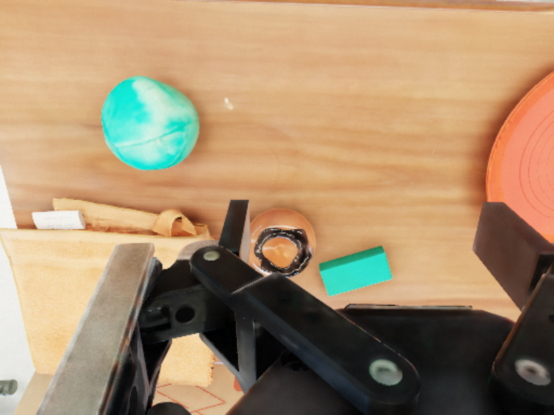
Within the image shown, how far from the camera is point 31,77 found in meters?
0.32

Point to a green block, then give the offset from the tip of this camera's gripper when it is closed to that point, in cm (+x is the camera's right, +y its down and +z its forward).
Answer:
(337, 270), offset (2.0, 5.6, 20.0)

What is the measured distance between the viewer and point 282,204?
359 millimetres

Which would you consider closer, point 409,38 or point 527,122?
point 409,38

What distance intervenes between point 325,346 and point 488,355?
0.112ft

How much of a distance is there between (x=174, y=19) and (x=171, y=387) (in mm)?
357

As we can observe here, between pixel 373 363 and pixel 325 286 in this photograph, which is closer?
pixel 373 363

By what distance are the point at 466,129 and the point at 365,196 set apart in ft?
0.31

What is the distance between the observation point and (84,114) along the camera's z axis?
327 millimetres

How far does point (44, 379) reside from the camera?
0.45m

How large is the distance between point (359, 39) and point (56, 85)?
23.0cm

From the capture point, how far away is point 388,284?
393mm

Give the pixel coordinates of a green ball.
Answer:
(162, 132)

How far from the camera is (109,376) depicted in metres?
0.07

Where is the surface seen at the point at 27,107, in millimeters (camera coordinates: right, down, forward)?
(-194, -78, 326)

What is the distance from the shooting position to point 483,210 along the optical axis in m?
0.15

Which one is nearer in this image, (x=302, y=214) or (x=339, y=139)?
(x=339, y=139)

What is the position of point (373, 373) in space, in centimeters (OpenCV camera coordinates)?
(1.7, 2.9, 7.2)

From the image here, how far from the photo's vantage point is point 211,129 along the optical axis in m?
0.33
